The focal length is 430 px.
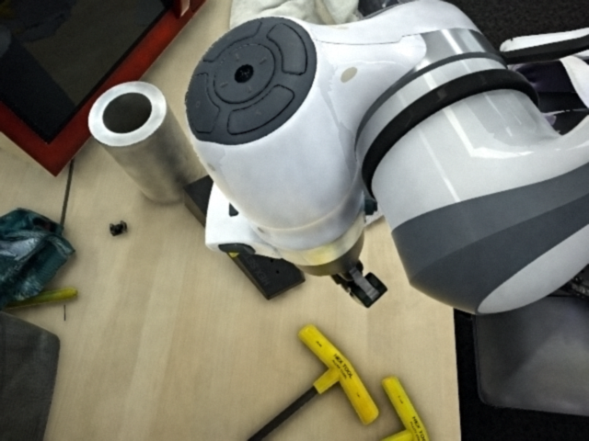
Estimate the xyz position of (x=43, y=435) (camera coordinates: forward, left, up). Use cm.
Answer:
(53.6, 31.2, -26.8)

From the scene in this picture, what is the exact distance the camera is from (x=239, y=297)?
586mm

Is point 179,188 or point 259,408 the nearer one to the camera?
point 259,408

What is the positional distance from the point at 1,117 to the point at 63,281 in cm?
23.4

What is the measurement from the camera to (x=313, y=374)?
53.7cm

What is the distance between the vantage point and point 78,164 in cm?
70.2

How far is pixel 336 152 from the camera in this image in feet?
0.725

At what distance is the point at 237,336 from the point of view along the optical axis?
1.852 ft

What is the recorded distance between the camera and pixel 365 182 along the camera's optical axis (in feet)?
0.806

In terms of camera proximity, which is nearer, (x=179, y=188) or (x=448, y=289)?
(x=448, y=289)

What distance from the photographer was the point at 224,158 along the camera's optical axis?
0.665 ft

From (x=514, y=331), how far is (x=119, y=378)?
56.6cm

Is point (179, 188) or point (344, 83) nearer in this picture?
point (344, 83)

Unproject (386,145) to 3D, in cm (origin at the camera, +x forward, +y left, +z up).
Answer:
(21.6, -4.6, 3.8)

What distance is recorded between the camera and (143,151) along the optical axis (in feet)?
1.742

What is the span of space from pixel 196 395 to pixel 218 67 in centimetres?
45.2

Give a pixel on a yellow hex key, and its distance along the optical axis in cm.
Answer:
[33, 300], 59.7 cm

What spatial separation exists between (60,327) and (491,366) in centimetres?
61.6

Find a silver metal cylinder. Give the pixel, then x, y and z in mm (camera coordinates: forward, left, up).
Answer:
[165,161], at (567, 170, 78)
